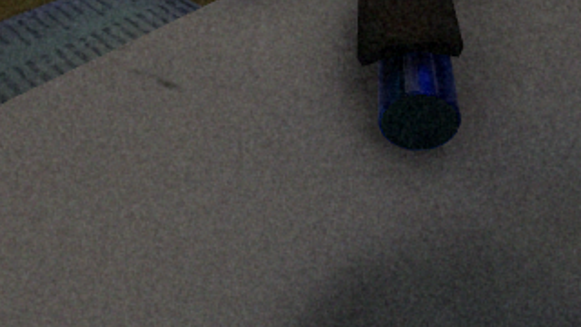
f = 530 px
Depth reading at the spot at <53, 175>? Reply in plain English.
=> About 0.127m from the camera.
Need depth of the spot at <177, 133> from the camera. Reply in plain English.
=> 0.138m or so.
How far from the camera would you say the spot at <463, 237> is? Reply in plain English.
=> Its depth is about 0.120m.
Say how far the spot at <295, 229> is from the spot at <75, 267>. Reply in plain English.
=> The distance is about 0.046m.
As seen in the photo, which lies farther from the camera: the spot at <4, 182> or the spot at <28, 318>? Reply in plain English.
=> The spot at <4, 182>, I'd say.
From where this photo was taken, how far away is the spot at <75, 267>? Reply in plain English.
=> Looks like 0.112m.
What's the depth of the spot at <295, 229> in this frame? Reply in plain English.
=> Roughly 0.120m from the viewpoint.
